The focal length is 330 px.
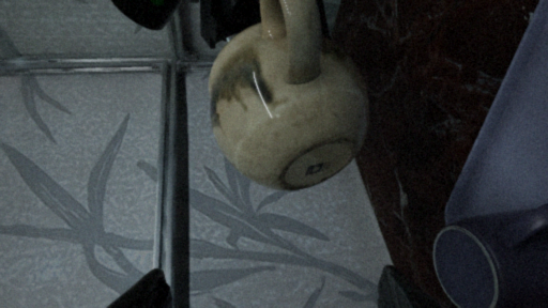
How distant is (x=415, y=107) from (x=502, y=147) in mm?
152

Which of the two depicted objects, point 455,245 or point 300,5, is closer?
point 300,5

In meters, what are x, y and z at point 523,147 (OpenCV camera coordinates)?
(0.233, -0.006, 0.304)

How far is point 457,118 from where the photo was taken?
15.23 inches

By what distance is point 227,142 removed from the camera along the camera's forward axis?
7.54 inches

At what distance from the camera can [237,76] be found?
0.593ft

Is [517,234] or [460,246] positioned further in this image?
[460,246]

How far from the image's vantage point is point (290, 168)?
18.6 cm

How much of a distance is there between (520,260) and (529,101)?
147 millimetres

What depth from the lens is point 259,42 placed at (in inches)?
7.36

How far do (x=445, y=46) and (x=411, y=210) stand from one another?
235 mm

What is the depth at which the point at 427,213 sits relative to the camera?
45.3cm

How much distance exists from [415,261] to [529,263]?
26.1cm

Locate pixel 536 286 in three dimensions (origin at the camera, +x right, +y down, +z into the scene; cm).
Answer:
(19.2, 9.6, 23.7)

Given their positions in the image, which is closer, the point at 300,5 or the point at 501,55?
the point at 300,5

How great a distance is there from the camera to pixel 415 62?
0.46 m

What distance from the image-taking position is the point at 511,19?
1.021ft
